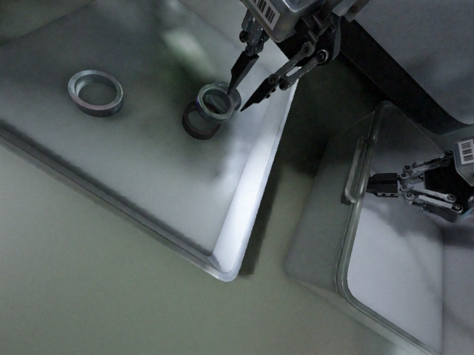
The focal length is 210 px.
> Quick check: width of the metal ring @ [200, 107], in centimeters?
5.1 centimeters
